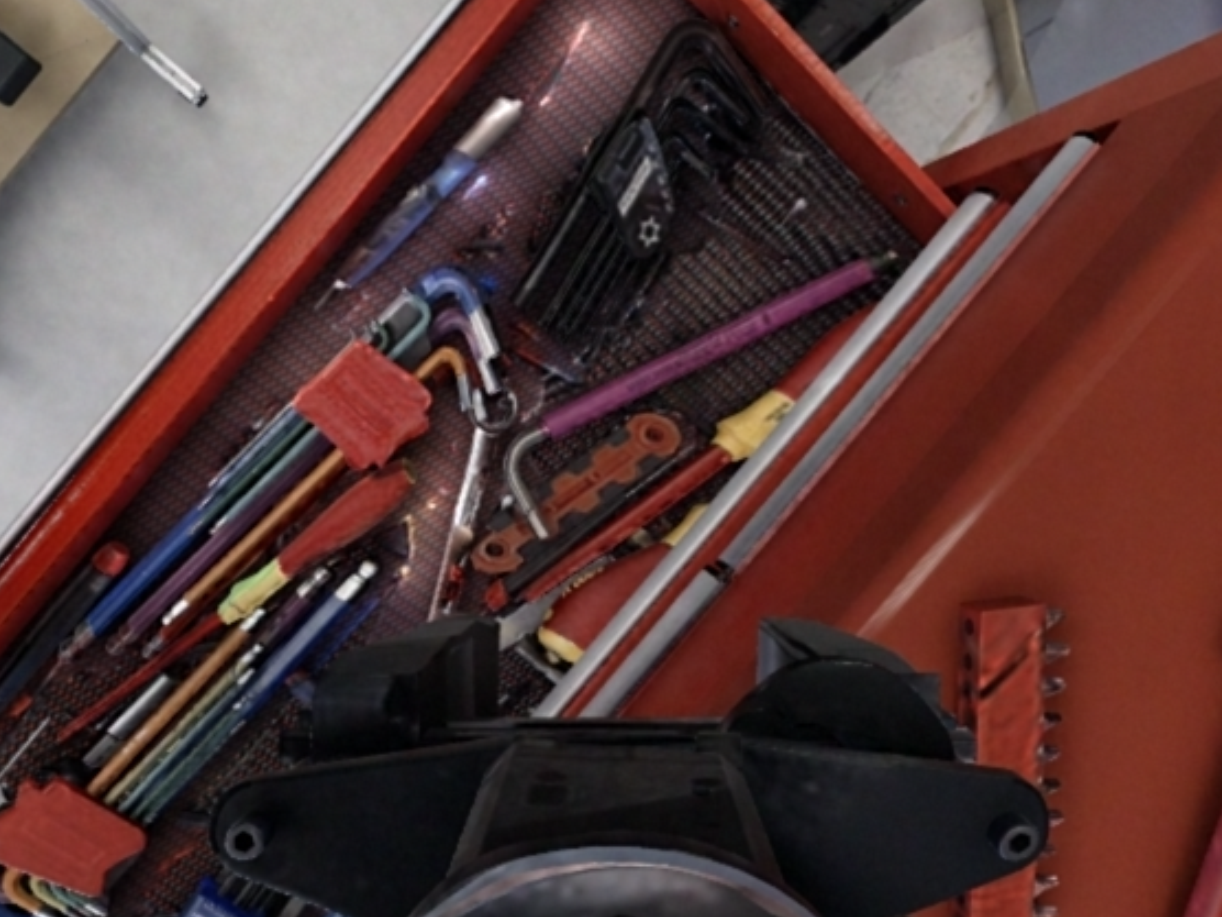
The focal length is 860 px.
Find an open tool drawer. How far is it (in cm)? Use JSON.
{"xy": [181, 392], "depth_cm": 31.9}
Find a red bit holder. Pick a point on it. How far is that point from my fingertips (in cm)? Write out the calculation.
Where the fingertips would meet: at (627, 674), depth ≈ 16.7 cm
Red bit holder: at (992, 625), depth ≈ 18.7 cm
Forward = object depth - fingertip depth = 18.7 - 16.7 = 2.0 cm
Right of the fingertips ≈ 8.0 cm
Down from the fingertips ≈ -0.7 cm
Distance = √(forward² + right² + down²) = √(2.0² + 8.0² + (-0.7)²) = 8.3 cm
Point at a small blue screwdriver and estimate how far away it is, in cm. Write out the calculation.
Location: (493, 119)
Opposite edges: (316, 309), (518, 99)
Size in pixels = √((518 - 316)² + (309 - 99)²) = 291 px
Real size ≈ 11.7 cm
Distance = focal length · real size / size in pixels = 860 · 11.7 / 291 = 34.6 cm
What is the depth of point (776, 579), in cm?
24.2
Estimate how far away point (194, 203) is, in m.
1.05
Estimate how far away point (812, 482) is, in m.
0.27
